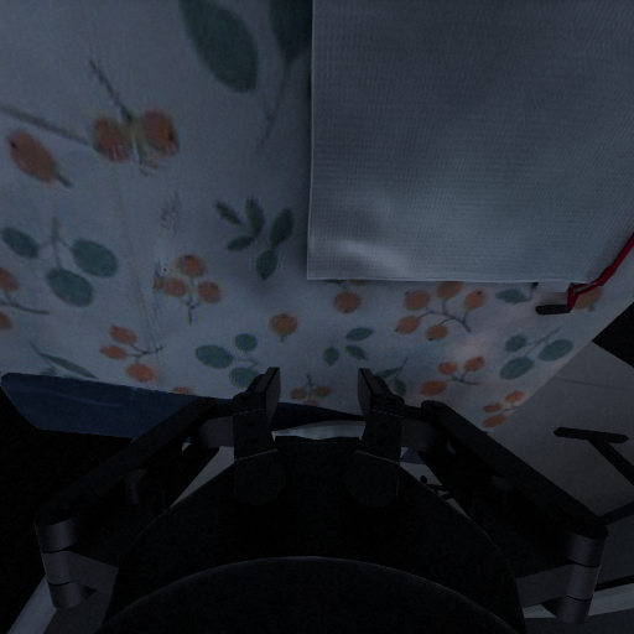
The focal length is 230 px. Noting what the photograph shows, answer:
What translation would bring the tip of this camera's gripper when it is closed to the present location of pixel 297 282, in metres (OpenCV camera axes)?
(-0.017, -0.072, 0.039)

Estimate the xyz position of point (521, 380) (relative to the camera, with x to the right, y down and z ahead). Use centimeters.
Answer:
(23.5, 7.3, 26.4)

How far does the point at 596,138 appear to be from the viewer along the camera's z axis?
0.459 feet

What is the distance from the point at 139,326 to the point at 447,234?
0.883 ft

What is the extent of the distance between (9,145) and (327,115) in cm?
19.0

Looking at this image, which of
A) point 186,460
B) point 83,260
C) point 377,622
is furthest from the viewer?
point 83,260

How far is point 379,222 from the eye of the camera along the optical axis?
0.163 m

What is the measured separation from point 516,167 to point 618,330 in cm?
30.9

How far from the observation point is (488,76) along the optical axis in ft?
0.403

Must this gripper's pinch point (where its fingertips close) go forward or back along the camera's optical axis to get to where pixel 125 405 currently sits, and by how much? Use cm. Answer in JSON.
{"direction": "forward", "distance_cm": 11.8}

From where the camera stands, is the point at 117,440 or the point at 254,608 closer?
the point at 254,608

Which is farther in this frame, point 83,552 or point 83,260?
point 83,260

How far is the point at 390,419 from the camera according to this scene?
85 mm

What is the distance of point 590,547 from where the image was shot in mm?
51

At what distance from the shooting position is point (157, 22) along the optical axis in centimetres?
11.3

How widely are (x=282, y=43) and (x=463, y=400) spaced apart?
0.352m

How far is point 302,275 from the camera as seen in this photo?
187 mm

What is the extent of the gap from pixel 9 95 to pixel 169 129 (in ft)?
0.270

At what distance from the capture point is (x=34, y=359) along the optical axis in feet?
0.745

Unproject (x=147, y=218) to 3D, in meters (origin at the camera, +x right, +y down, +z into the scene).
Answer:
(-0.118, -0.069, 0.161)

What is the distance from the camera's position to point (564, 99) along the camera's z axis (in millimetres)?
129

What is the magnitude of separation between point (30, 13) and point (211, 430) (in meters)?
0.216

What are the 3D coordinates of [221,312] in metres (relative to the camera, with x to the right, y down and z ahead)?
(-0.085, -0.004, 0.204)

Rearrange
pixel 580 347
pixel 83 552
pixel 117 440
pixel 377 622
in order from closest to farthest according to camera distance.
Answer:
1. pixel 377 622
2. pixel 83 552
3. pixel 580 347
4. pixel 117 440

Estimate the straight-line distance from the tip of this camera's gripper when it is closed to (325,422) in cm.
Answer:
16.0

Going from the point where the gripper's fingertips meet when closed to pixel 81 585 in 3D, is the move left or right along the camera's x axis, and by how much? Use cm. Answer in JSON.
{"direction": "left", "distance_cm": 5.9}

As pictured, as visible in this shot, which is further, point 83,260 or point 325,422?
point 325,422
